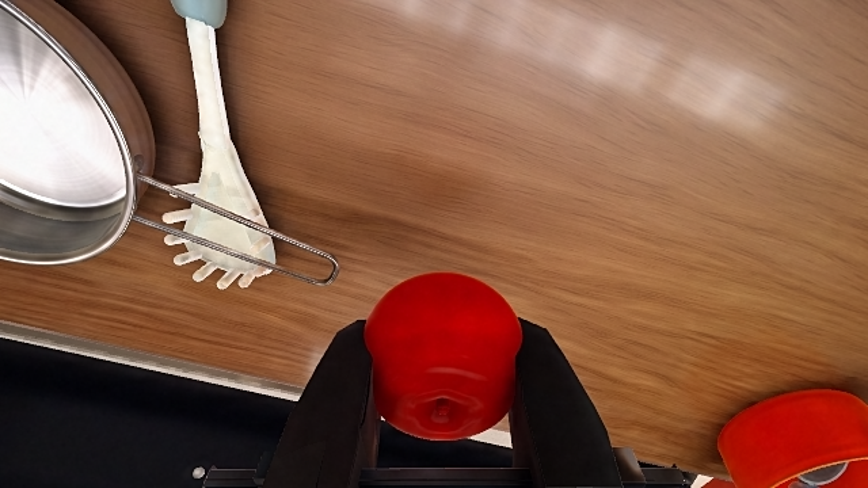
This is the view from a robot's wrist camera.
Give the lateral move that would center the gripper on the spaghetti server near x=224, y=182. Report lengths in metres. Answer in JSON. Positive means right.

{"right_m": -0.077}

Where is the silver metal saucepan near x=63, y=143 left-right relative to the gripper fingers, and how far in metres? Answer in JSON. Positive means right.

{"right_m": -0.137}

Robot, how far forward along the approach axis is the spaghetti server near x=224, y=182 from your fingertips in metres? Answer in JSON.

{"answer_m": 0.051}

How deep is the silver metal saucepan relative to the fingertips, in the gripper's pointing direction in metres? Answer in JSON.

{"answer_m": 0.062}

